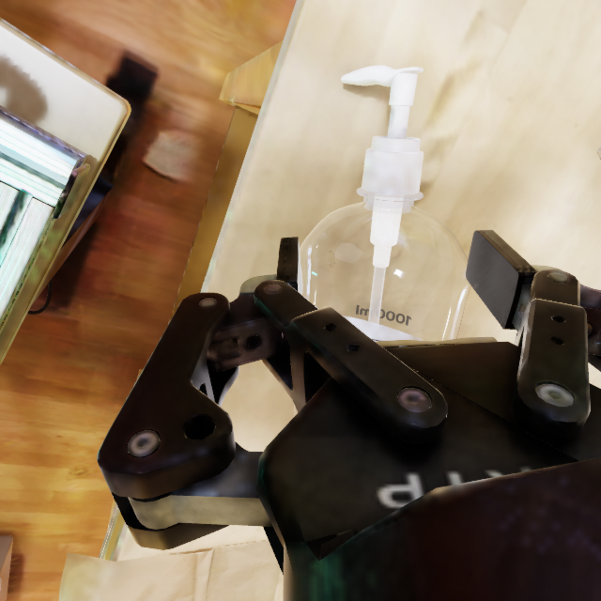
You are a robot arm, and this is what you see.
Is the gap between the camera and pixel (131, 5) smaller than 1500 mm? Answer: Yes
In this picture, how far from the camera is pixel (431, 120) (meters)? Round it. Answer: 0.24
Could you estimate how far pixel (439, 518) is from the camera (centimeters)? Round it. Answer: 4
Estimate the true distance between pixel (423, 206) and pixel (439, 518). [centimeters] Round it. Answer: 25
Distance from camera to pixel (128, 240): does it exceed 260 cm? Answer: No
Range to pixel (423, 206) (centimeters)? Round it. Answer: 27
